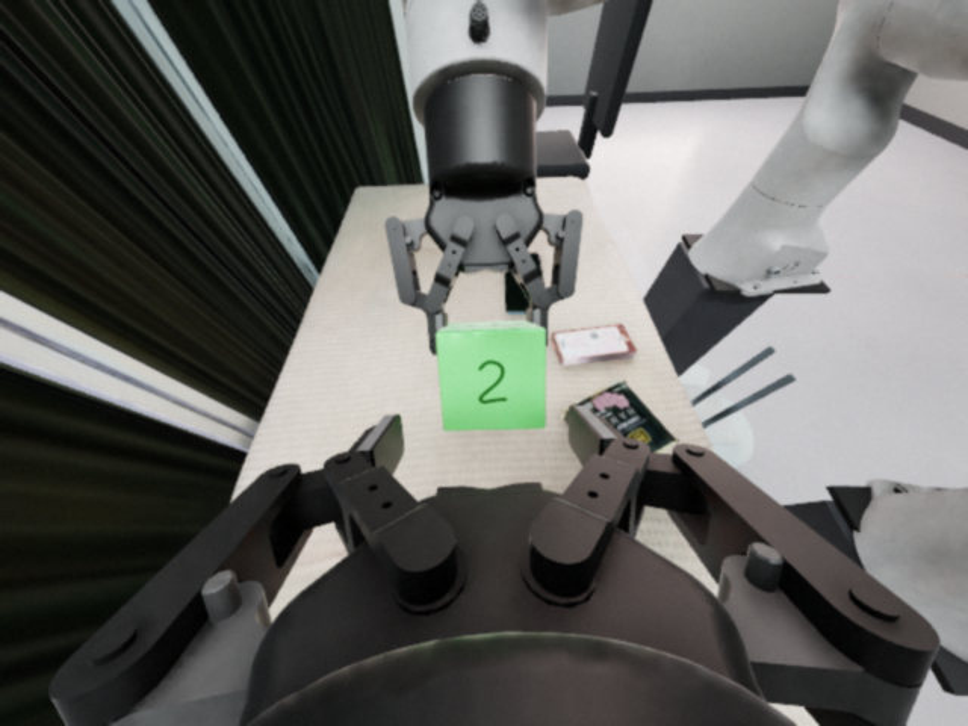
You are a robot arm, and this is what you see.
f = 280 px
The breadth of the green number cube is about 7.0 cm.
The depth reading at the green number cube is 18.3 cm.
